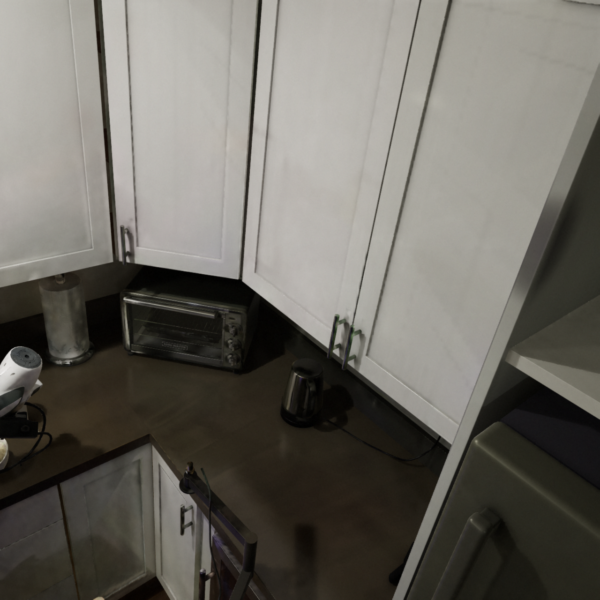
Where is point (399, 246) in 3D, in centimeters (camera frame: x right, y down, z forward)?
(20.9, -11.2, 111.9)

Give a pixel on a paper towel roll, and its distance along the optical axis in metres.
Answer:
[66, 333], 1.795 metres

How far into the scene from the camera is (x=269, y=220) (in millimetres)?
1445

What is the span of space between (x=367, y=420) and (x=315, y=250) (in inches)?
29.07

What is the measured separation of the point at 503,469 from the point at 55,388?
1.57 m

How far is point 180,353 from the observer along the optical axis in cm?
189.9

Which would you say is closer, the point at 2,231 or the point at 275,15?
the point at 275,15

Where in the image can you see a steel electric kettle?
(303,422)

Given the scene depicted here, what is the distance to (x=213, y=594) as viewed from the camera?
1626 millimetres

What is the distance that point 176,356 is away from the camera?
190.7cm

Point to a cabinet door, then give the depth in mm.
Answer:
(175, 134), 1423 mm

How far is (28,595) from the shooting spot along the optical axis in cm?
165.1

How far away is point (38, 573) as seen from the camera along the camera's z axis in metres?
1.64

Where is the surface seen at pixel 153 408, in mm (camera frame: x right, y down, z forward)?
(-480, 353, 1736)

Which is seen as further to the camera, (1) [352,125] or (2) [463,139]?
(1) [352,125]

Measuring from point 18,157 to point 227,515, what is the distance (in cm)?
99.9

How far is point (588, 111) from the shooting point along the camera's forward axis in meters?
0.50

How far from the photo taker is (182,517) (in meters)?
1.53

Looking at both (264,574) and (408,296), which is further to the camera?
(264,574)

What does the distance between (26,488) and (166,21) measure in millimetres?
1261
